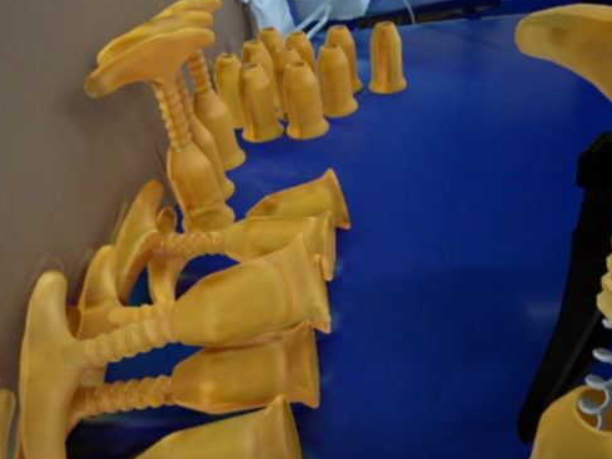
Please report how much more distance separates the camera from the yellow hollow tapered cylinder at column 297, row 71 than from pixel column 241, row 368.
approx. 17.4 centimeters

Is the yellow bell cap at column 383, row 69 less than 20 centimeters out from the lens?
no

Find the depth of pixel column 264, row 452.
approx. 15.9 centimeters

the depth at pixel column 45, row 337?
approx. 19.4 centimeters

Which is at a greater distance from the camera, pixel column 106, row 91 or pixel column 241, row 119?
pixel column 241, row 119

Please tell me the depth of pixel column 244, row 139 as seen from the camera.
approx. 39.9 centimeters

